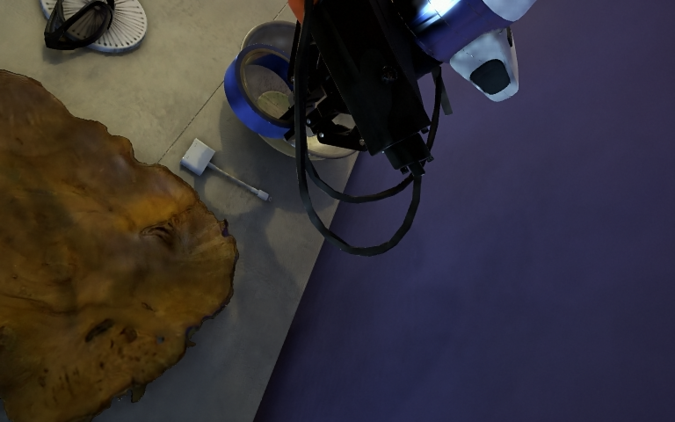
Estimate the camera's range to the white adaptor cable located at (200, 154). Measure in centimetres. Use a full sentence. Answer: The estimated depth of the white adaptor cable located at (200, 154) from the camera is 45.9 cm.
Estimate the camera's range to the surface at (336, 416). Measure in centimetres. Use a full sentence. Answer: The estimated depth of the surface at (336, 416) from the camera is 35.4 cm.
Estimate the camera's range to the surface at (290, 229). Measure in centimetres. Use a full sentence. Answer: The estimated depth of the surface at (290, 229) from the camera is 51.3 cm.
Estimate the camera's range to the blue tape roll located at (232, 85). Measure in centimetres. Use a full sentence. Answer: The estimated depth of the blue tape roll located at (232, 85) from the camera is 38.0 cm.
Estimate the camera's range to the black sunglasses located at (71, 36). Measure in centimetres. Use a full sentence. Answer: The estimated depth of the black sunglasses located at (71, 36) from the camera is 39.8 cm.
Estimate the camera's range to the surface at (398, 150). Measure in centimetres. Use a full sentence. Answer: The estimated depth of the surface at (398, 150) from the camera is 22.7 cm.
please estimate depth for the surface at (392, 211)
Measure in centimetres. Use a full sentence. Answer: The distance from the camera to the surface at (392, 211) is 48.0 cm.
